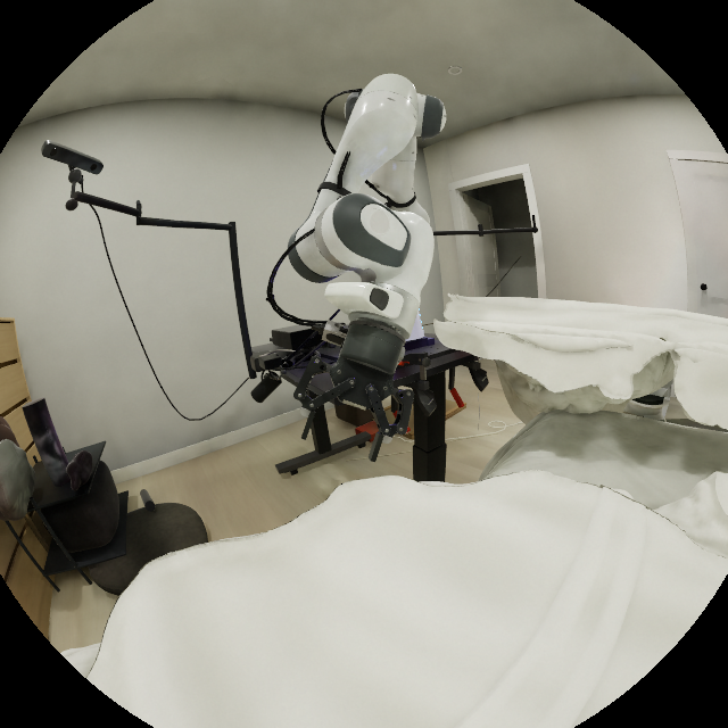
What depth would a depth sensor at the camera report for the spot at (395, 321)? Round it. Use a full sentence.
The distance between the camera and the spot at (395, 321) comes out to 0.35 metres.
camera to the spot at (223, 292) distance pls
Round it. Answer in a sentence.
The distance between the lens and the spot at (223, 292) is 1.78 metres.
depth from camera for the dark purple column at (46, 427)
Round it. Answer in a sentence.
The camera sees the dark purple column at (46, 427) at a depth of 0.61 metres.
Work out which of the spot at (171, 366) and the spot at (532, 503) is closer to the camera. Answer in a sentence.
Of the two, the spot at (171, 366) and the spot at (532, 503), the one nearest the camera is the spot at (532, 503).
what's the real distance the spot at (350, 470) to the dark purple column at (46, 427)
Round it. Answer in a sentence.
Going straight from the spot at (350, 470) to the dark purple column at (46, 427) covers 1.53 metres.
